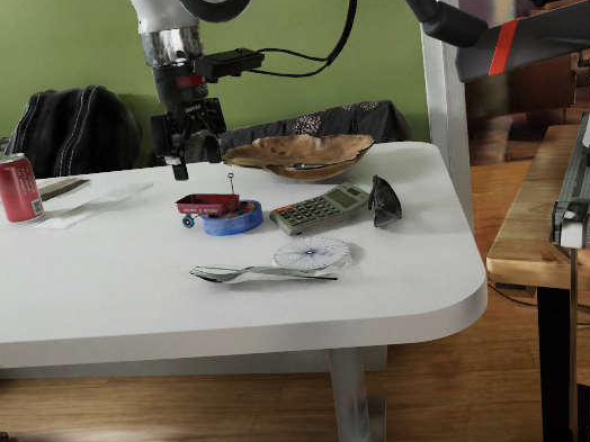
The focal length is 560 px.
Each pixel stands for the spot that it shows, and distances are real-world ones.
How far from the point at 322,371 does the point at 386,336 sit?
119.9cm

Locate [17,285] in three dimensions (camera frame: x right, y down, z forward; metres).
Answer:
(-0.382, 0.087, 0.803)

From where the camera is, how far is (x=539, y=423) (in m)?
1.374

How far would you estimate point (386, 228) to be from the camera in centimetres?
79.2

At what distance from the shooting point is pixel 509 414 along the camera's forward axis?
1.418 meters

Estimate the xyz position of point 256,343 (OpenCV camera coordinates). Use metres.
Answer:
(-0.040, 0.130, 0.607)

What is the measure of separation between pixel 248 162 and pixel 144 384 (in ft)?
3.447

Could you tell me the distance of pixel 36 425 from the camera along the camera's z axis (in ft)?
5.650

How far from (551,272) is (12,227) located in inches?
36.36

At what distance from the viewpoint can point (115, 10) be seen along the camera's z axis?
72.50 inches

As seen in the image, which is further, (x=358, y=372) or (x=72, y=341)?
(x=358, y=372)

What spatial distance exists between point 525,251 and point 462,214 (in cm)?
17.7

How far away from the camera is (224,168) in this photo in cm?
126.3

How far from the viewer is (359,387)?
1.056 m

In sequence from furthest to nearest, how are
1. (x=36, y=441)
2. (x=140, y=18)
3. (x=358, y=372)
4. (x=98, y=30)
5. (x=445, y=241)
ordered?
(x=98, y=30), (x=36, y=441), (x=358, y=372), (x=140, y=18), (x=445, y=241)

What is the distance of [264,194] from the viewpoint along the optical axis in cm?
103.5

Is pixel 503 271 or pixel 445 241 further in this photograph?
pixel 445 241
